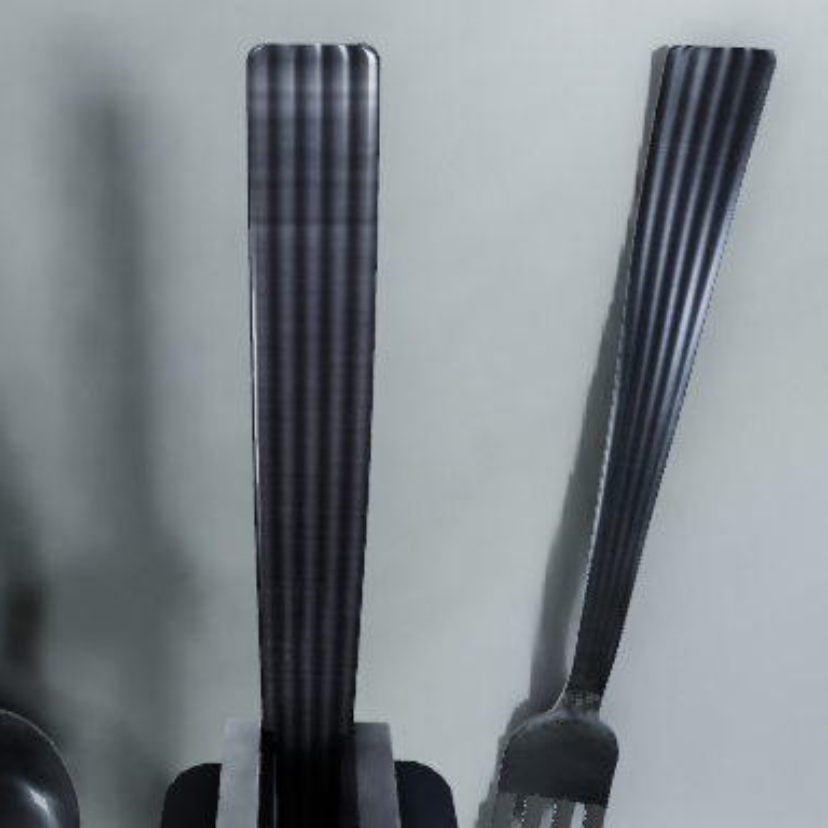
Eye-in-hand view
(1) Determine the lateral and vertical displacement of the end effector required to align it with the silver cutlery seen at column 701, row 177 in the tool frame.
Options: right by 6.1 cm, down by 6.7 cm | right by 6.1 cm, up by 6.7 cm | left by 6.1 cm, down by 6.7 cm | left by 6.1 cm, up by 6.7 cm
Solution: right by 6.1 cm, up by 6.7 cm
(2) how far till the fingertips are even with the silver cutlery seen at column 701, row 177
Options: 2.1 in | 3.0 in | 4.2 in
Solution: 2.1 in
